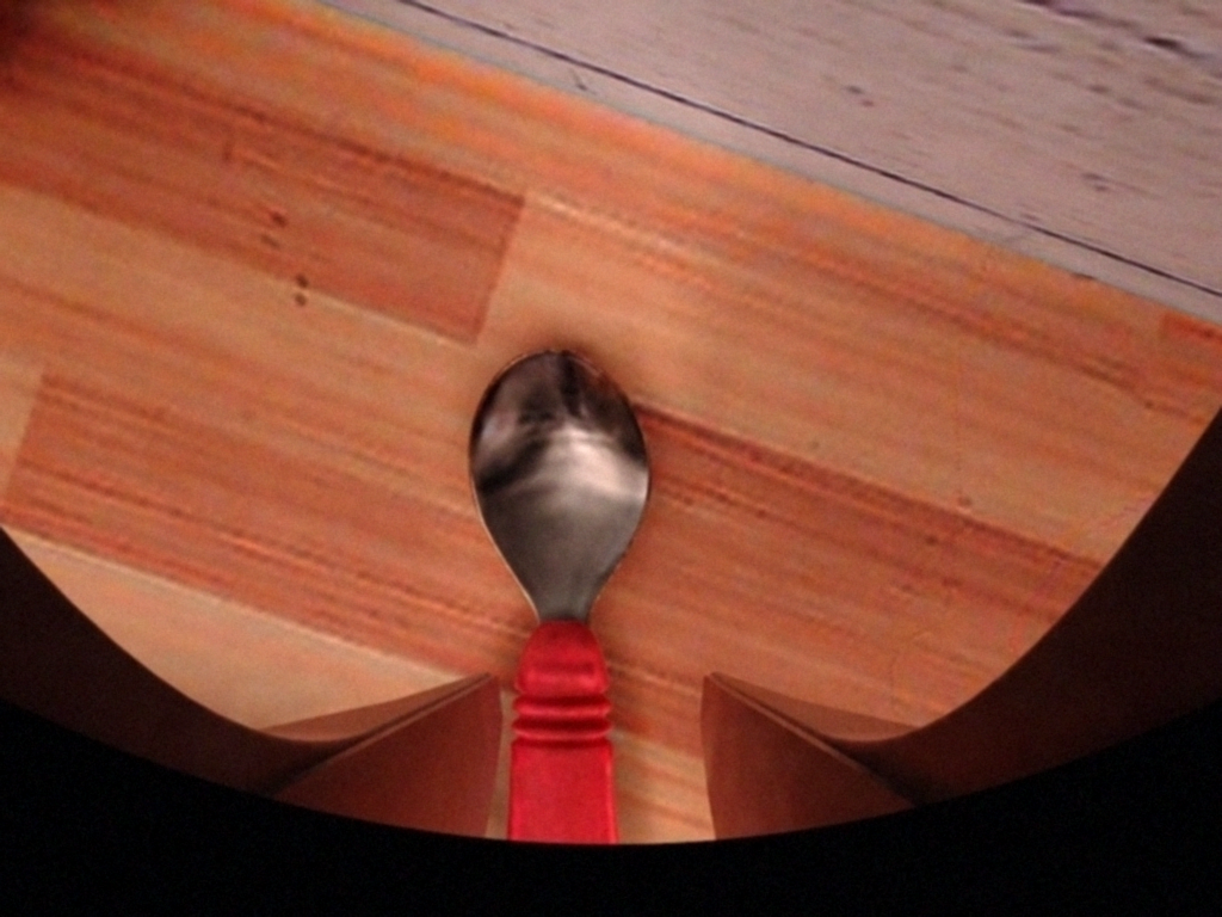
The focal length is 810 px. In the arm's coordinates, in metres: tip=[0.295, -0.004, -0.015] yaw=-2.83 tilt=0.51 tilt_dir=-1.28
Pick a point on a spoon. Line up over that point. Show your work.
Spoon: pixel (561, 479)
Going straight down, the gripper lands at: (601, 662)
Error right in the picture ≈ -0.007 m
Error up in the picture ≈ 0.033 m
Picture right, in the arm's axes = (cos(yaw), sin(yaw)) = (cos(-2.83), sin(-2.83)) = (-0.952, -0.307)
Picture up, in the arm's axes = (-sin(yaw), cos(yaw)) = (0.307, -0.952)
Move = error right × picture right + error up × picture up = -0.007 × (-0.952, -0.307) + 0.033 × (0.307, -0.952) = (0.017, -0.029) m
New position = tip + move = (0.295, -0.004) + (0.017, -0.029) = (0.312, -0.033) m
Length of the move = √(0.017² + (-0.029)²) = 0.034 m
Lined up before the move (within 0.02 m)? 0.034 ≥ 0.02, so no
